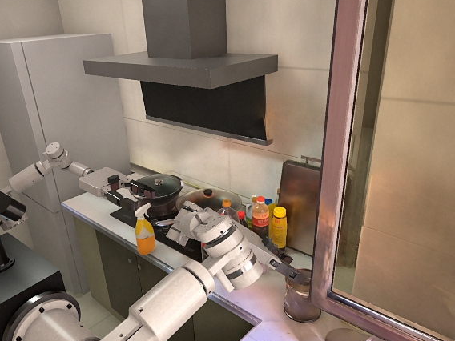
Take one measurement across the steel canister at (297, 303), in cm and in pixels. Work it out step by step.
Real size ≈ 14.5 cm
Endpoints: (284, 295), (319, 317)
Size in the image = √((319 - 284)² + (317 - 295)²) = 41 px
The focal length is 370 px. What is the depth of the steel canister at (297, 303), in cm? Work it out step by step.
Distance = focal length × real size / size in the image = 370 × 14.5 / 41 = 130.9 cm
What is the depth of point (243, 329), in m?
1.48
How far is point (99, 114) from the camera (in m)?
2.42
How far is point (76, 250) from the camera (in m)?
2.56
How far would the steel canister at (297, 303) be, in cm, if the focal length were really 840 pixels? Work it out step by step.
Distance = focal length × real size / size in the image = 840 × 14.5 / 41 = 297.1 cm
